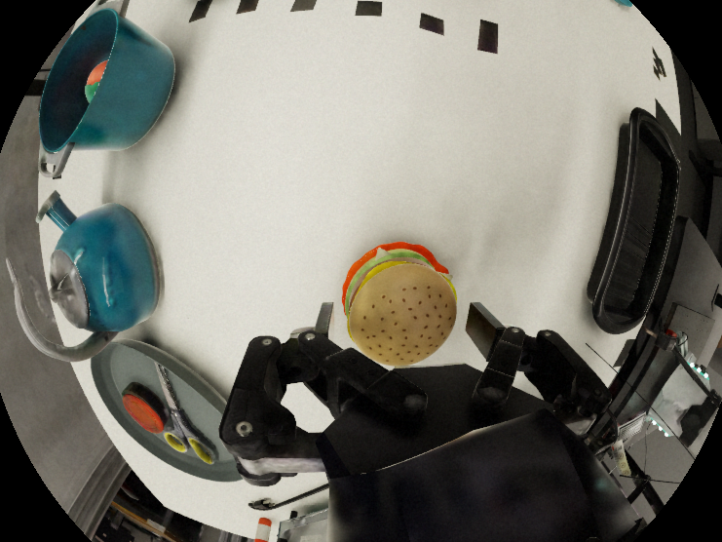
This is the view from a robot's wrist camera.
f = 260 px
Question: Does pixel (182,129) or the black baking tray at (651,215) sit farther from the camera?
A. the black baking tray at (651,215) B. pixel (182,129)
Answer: A

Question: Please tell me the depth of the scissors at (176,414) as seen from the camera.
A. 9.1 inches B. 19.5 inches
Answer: A

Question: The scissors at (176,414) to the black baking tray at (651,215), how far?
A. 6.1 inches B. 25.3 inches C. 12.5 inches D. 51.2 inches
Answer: B

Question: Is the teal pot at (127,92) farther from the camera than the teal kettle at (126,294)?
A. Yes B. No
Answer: B

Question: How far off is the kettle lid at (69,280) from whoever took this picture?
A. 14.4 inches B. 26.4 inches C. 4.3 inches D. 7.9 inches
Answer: C

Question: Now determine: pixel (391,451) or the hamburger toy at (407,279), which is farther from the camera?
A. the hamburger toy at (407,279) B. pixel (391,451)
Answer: A

